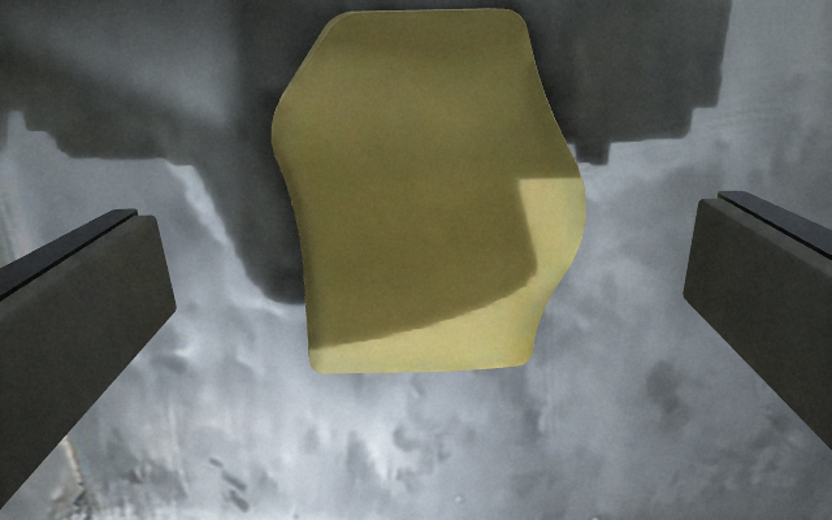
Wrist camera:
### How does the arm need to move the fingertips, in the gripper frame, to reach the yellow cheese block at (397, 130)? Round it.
left 1 centimetre, up 1 centimetre, forward 4 centimetres

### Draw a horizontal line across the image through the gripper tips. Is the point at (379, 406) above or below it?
below

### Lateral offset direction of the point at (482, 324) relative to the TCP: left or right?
right

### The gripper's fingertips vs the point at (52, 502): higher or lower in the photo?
higher

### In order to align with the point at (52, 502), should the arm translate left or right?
left

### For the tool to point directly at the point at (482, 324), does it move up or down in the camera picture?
down

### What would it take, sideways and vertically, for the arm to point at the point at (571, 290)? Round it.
right 4 centimetres, down 3 centimetres

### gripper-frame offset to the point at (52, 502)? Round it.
left 13 centimetres, down 12 centimetres, forward 6 centimetres

